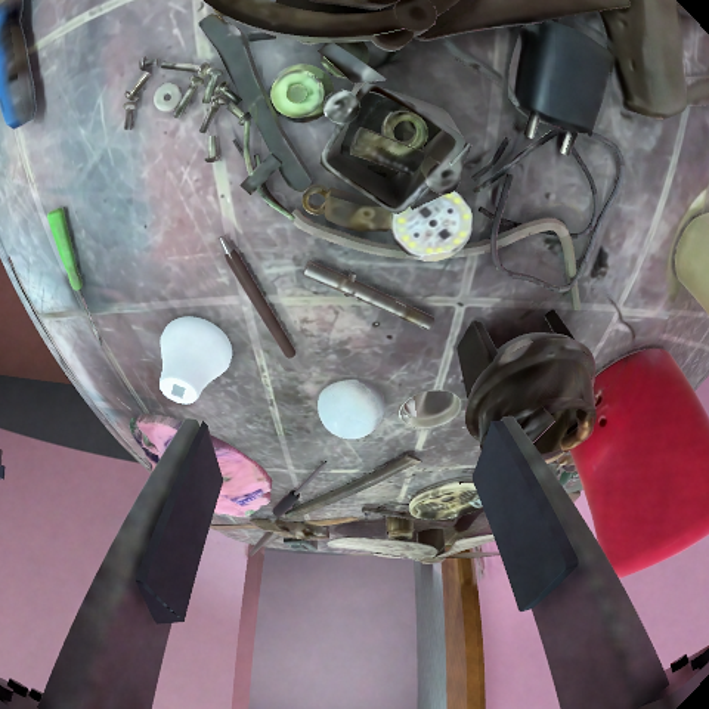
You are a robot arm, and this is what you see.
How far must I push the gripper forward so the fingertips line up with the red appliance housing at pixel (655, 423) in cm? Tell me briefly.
7.7 centimeters along the approach axis.
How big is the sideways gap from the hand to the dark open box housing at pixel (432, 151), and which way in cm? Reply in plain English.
3.6 centimeters to the right to line up with the dark open box housing at pixel (432, 151).
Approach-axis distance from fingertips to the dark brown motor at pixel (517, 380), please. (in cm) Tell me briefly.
Roughly 8.8 centimeters.
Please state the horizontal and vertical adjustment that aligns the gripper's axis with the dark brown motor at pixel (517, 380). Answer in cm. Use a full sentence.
It's 10.2 centimeters to the right and 3.3 centimeters down in the gripper's frame.
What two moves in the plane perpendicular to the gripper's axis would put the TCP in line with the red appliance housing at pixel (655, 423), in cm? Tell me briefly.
Go 26.0 centimeters to the right and 7.5 centimeters down.
